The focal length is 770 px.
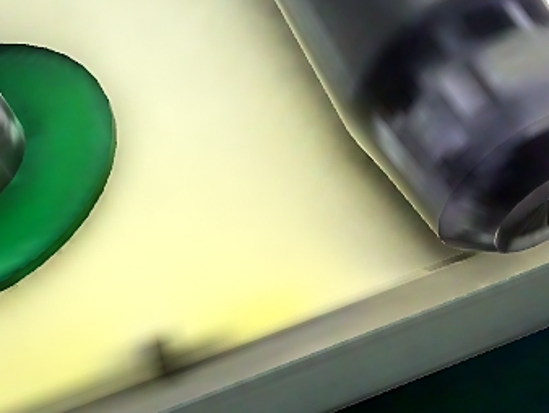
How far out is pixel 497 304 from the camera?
0.178m

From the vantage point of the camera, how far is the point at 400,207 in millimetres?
167

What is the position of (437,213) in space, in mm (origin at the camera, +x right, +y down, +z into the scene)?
(29, 1, 134)

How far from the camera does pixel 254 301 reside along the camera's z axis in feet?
0.527

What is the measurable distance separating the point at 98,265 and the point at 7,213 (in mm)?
25

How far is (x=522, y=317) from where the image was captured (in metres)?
0.189

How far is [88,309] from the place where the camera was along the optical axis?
0.167 metres

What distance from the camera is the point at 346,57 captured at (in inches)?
5.68

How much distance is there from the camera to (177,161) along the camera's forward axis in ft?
0.607

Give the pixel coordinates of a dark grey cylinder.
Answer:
(390, 47)

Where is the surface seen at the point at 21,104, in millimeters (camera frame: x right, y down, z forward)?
(-62, -26, 199)

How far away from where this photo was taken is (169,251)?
0.171 metres
